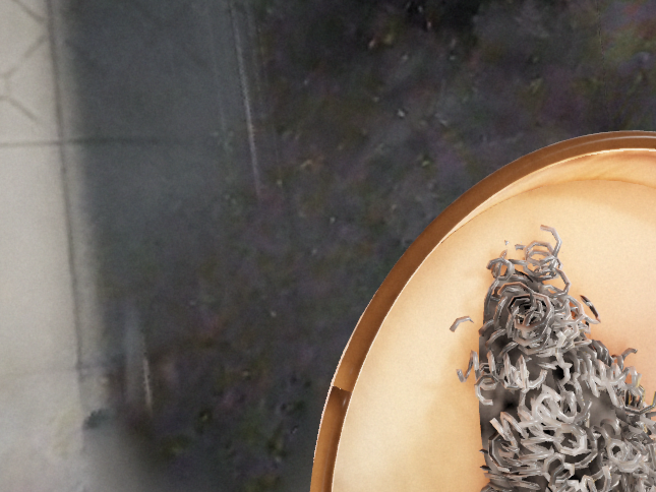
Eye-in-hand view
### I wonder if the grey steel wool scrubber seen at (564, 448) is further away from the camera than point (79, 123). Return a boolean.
False

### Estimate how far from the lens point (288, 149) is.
103.8 centimetres.

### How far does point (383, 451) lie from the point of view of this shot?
11.8 centimetres.

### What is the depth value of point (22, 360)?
90.9 centimetres.

